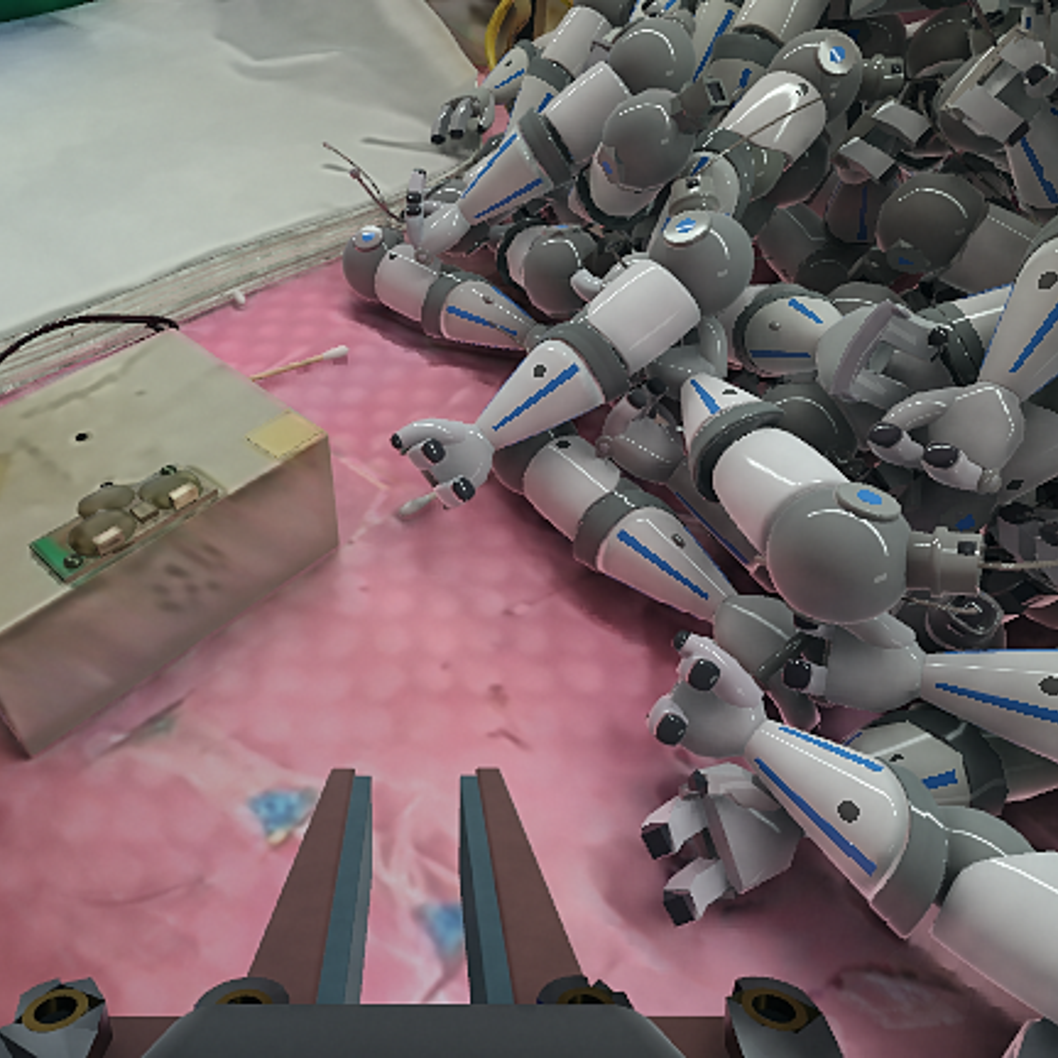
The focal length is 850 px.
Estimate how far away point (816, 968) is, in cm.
21.3
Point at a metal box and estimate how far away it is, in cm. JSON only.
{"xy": [189, 466], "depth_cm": 26.6}
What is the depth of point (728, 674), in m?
0.22
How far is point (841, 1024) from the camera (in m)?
0.20
